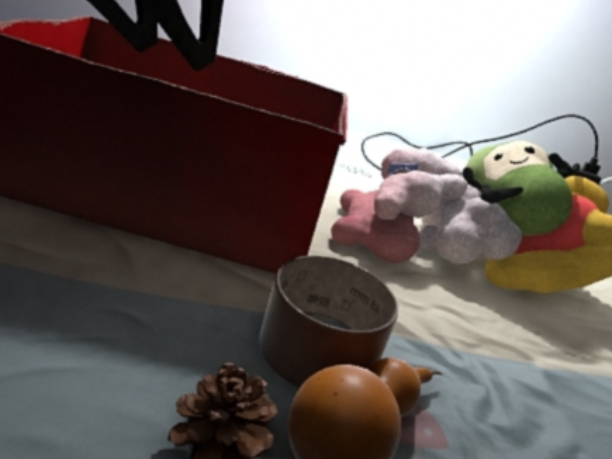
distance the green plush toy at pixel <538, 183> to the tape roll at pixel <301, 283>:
24.3 centimeters
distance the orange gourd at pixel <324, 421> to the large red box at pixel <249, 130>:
20.4 centimeters
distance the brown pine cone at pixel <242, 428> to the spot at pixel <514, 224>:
32.1 centimeters
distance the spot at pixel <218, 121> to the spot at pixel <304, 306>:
14.6 centimeters
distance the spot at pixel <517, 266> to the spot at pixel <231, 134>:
29.4 centimeters
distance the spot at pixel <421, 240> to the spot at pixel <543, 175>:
13.1 centimeters
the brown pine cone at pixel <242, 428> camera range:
22.0 centimeters
